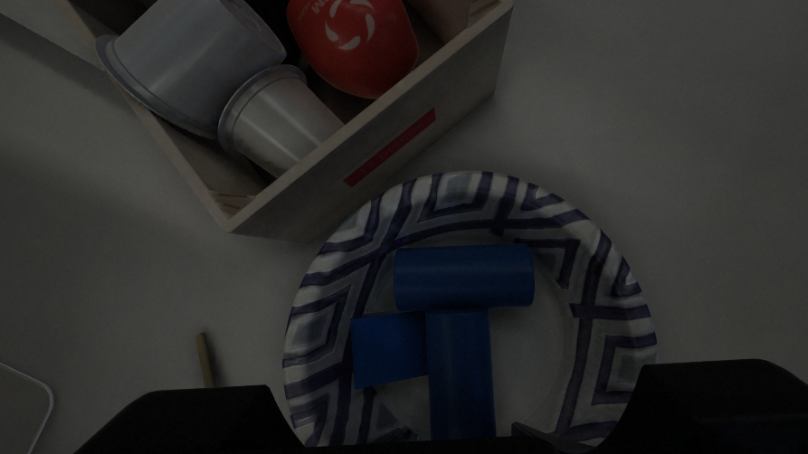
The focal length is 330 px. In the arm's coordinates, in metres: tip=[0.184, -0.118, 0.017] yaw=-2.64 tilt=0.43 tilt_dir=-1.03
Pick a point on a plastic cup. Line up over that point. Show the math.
Plastic cup: pixel (182, 61)
Where the gripper would land: (457, 415)
Gap right in the picture ≈ -0.089 m
Gap up in the picture ≈ 0.150 m
Picture right, in the arm's axes = (cos(yaw), sin(yaw)) = (cos(-2.64), sin(-2.64)) = (-0.877, -0.481)
Picture up, in the arm's axes = (-sin(yaw), cos(yaw)) = (0.481, -0.877)
Move = gap right × picture right + gap up × picture up = -0.089 × (-0.877, -0.481) + 0.150 × (0.481, -0.877) = (0.150, -0.089) m
Target = tip + move = (0.184, -0.118) + (0.150, -0.089) = (0.334, -0.207) m
Length of the move = √(0.150² + (-0.089)²) = 0.174 m
Already lined up (within 0.02 m)? 0.174 ≥ 0.02, so no
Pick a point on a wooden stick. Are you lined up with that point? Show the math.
Wooden stick: pixel (203, 345)
Where the gripper would land: (457, 415)
Gap right in the picture ≈ -0.127 m
Gap up in the picture ≈ 0.040 m
Picture right, in the arm's axes = (cos(yaw), sin(yaw)) = (cos(-2.64), sin(-2.64)) = (-0.877, -0.481)
Picture up, in the arm's axes = (-sin(yaw), cos(yaw)) = (0.481, -0.877)
Move = gap right × picture right + gap up × picture up = -0.127 × (-0.877, -0.481) + 0.040 × (0.481, -0.877) = (0.131, 0.026) m
Target = tip + move = (0.184, -0.118) + (0.131, 0.026) = (0.315, -0.092) m
Length of the move = √(0.131² + 0.026²) = 0.134 m
Lined up (within 0.02 m)? 0.134 ≥ 0.02, so no
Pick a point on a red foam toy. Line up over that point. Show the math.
Red foam toy: pixel (332, 11)
Where the gripper would land: (457, 415)
Gap right in the picture ≈ -0.039 m
Gap up in the picture ≈ 0.176 m
Picture right, in the arm's axes = (cos(yaw), sin(yaw)) = (cos(-2.64), sin(-2.64)) = (-0.877, -0.481)
Picture up, in the arm's axes = (-sin(yaw), cos(yaw)) = (0.481, -0.877)
Move = gap right × picture right + gap up × picture up = -0.039 × (-0.877, -0.481) + 0.176 × (0.481, -0.877) = (0.119, -0.136) m
Target = tip + move = (0.184, -0.118) + (0.119, -0.136) = (0.303, -0.254) m
Length of the move = √(0.119² + (-0.136)²) = 0.181 m
Already lined up (within 0.02 m)? 0.181 ≥ 0.02, so no
